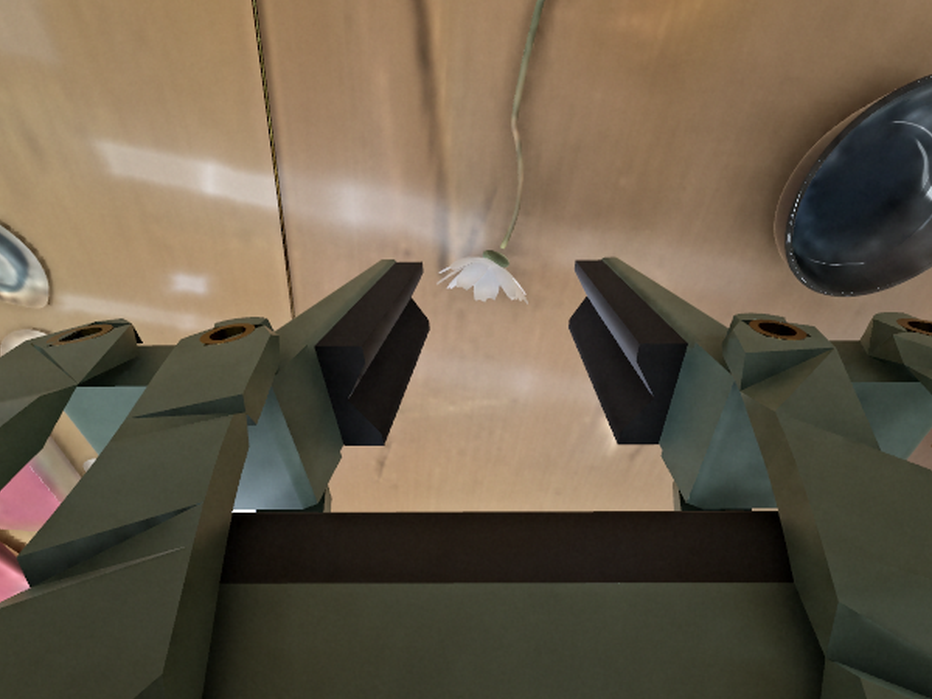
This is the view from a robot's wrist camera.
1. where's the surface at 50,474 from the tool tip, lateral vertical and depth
Should be 34.2 cm left, 17.7 cm down and 8.3 cm forward.
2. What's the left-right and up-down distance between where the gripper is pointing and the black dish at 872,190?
Correction is 18.4 cm right and 2.2 cm up.
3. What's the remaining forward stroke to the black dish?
Something like 8.6 cm.
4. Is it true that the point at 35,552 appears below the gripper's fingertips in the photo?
Yes.
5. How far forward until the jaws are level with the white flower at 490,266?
Approx. 6.3 cm.
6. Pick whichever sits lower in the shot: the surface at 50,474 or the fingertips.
In the shot, the surface at 50,474 appears lower than the fingertips.
